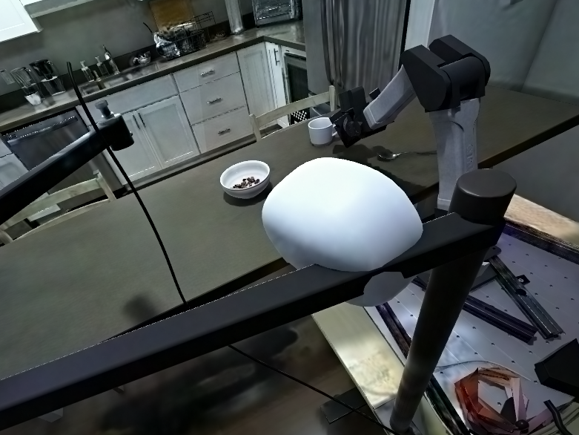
1. 20cm of clearance, enough for the white rounded casing? Answer yes or no.
Yes.
2. the depth at the white rounded casing (centimeters)? Roughly is fine.
Somewhere near 18cm.
